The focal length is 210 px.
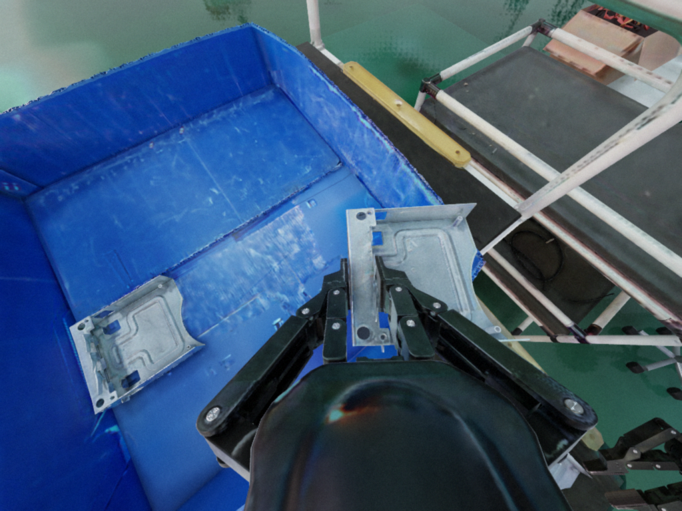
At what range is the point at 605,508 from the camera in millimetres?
368

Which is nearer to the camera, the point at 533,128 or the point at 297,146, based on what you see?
the point at 297,146

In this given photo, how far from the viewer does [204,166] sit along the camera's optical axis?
341 millimetres

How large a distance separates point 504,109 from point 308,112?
0.835 m

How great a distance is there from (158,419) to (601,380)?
1.939 meters

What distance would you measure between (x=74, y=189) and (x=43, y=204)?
1.75 inches

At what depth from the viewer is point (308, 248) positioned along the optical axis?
0.312m

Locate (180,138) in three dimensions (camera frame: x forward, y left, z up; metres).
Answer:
(0.354, 0.273, 0.200)

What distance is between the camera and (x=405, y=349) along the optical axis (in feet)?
0.285

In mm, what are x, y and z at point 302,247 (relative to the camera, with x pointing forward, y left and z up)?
(312, 58, 12)

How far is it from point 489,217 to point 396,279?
1.044ft

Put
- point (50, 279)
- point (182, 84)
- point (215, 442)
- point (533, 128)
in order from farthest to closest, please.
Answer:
1. point (533, 128)
2. point (182, 84)
3. point (50, 279)
4. point (215, 442)

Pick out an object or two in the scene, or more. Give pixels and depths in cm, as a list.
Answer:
- black flexible cord [510,243]: 96.4 cm
- silver metal accessory [163,346]: 26.5 cm

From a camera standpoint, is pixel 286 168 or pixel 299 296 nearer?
pixel 299 296

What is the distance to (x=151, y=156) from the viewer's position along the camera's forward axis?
34.2 cm

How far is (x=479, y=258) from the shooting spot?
0.744 feet

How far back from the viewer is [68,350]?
0.248 metres

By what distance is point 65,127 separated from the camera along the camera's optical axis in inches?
11.21
